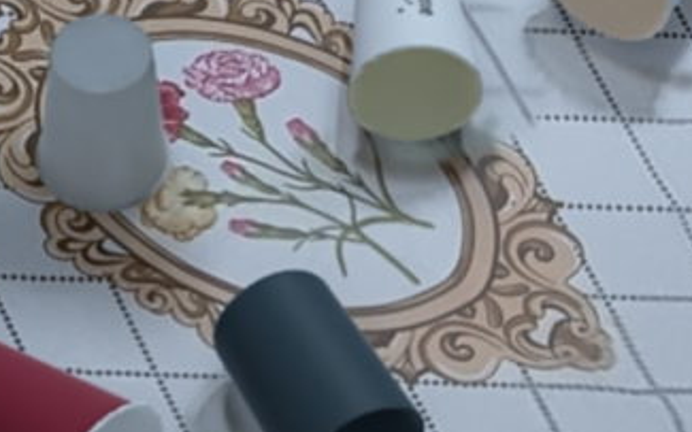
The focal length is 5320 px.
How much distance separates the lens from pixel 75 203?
2.742m

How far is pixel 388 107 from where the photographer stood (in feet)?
9.129

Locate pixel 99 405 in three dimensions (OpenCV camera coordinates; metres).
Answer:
(-0.120, 0.092, 2.575)

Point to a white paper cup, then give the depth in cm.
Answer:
(88, 135), 270.1 cm

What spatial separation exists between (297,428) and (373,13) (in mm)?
266

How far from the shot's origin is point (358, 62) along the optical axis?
2.743m

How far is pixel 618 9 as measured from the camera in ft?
9.277

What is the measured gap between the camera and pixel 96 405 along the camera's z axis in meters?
2.574

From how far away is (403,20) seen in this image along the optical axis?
8.997ft

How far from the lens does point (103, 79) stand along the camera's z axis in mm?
2688

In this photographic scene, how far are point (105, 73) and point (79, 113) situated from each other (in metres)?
0.024

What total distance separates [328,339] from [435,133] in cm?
19.6

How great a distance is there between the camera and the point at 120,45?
2701 millimetres

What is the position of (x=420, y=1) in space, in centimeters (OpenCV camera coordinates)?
(3.9, -11.1, 275.4)

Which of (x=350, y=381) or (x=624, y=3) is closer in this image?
(x=350, y=381)

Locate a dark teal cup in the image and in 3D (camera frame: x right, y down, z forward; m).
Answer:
[271,358], at (-0.037, 0.070, 2.617)

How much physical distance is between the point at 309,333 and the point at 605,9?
310 mm
